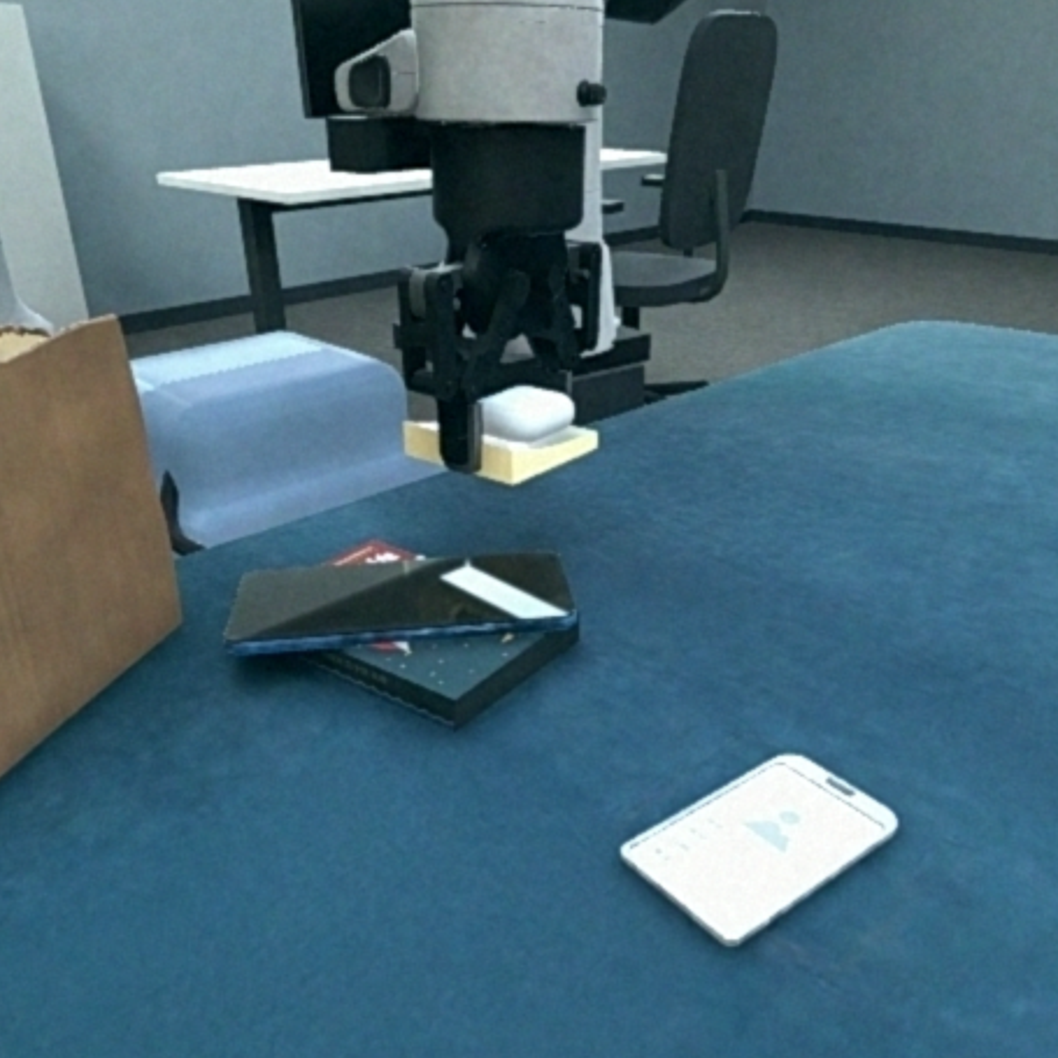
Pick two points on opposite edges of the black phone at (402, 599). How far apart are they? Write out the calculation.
Actual span: about 16.3 cm
Opposite edges: (230, 613), (569, 587)
Span in pixels = sqrt((569 - 230)^2 + (613 - 587)^2) = 340 px
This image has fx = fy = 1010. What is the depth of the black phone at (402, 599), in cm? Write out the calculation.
Depth = focal length * actual span / span in pixels = 1010 * 16.3 / 340 = 48.4 cm
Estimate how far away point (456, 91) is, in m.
0.447
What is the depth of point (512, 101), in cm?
44.4
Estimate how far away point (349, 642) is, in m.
0.468
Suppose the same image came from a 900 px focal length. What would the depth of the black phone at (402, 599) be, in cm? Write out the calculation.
Depth = focal length * actual span / span in pixels = 900 * 16.3 / 340 = 43.1 cm
